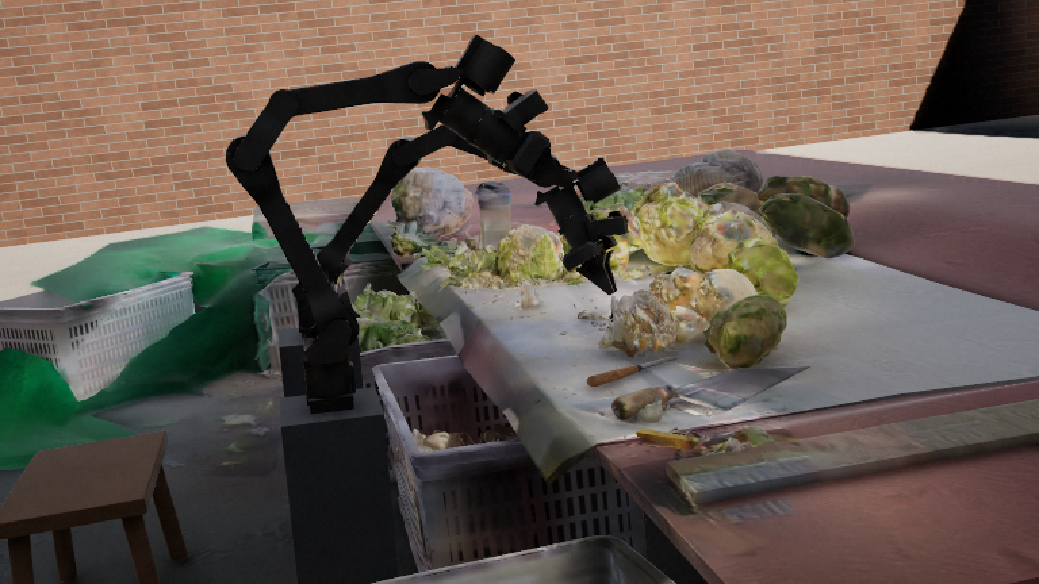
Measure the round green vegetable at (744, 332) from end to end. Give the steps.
Actual size ≈ 12.8 cm
Edges: (715, 354), (781, 305)
Size in pixels = √((781 - 715)² + (354 - 305)²) = 82 px
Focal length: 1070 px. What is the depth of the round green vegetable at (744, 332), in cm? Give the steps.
Depth = focal length · actual size / size in pixels = 1070 · 12.8 / 82 = 167.0 cm
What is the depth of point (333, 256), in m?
1.913
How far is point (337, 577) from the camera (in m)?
1.507
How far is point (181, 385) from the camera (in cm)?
309.3
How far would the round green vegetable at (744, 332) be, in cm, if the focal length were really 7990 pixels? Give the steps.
Depth = focal length · actual size / size in pixels = 7990 · 12.8 / 82 = 1247.2 cm
